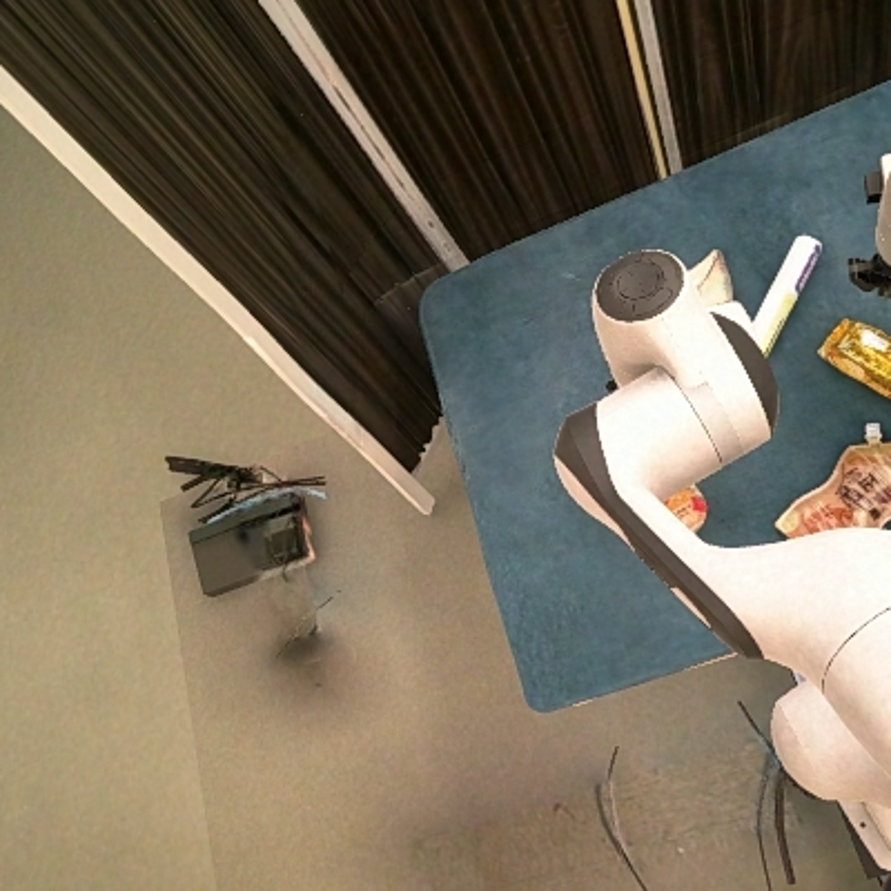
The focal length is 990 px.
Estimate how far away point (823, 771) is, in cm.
84.5
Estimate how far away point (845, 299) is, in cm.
137.7
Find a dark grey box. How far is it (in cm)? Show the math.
Pixel: (228, 542)
Endpoints: (196, 565), (309, 524)
Span in the image = √((309 - 196)² + (565 - 524)²) = 120 px
True span ≈ 30.2 cm
Depth = focal length × true span / span in the image = 990 × 30.2 / 120 = 249.2 cm
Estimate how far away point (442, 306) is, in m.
1.59
